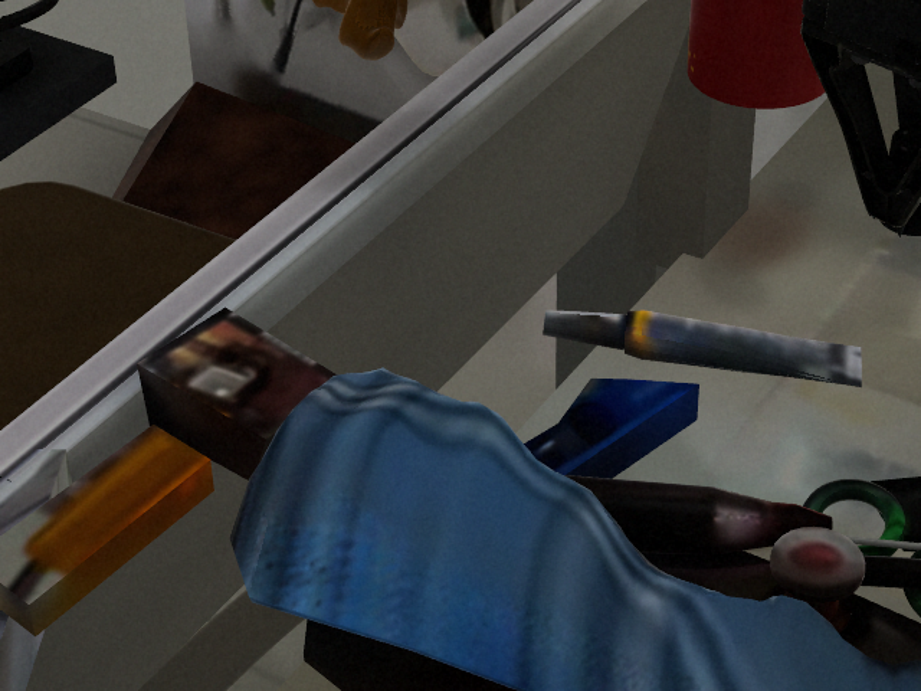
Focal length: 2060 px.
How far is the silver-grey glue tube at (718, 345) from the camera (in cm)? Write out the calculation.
Physical size ≈ 8.9 cm
Endpoints: (574, 325), (861, 366)
Apparent size = √((861 - 574)² + (366 - 325)²) = 290 px
Depth = focal length · physical size / apparent size = 2060 · 8.9 / 290 = 63.2 cm
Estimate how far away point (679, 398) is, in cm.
61.7
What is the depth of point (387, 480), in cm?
53.1
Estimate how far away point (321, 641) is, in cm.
55.3
